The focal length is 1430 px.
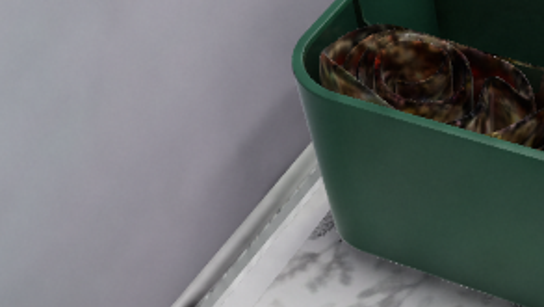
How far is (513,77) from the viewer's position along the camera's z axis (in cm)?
52.8

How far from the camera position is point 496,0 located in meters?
0.595

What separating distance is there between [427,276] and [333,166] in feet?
0.196

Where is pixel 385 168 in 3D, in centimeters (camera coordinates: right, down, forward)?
(4.1, 0.5, 51.2)

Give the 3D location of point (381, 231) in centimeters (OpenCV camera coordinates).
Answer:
(4.1, 2.9, 54.2)

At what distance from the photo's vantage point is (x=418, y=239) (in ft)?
1.746

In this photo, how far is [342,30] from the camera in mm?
553

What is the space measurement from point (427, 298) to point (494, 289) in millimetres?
26

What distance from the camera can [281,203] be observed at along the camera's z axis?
2.011ft

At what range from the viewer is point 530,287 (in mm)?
517

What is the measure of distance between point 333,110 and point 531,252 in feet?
0.279

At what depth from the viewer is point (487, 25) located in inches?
23.85

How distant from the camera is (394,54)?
0.547 m

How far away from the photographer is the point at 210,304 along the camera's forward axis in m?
0.583

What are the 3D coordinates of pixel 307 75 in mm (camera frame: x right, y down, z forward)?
(13, -28, 512)

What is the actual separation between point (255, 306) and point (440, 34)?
0.511 ft
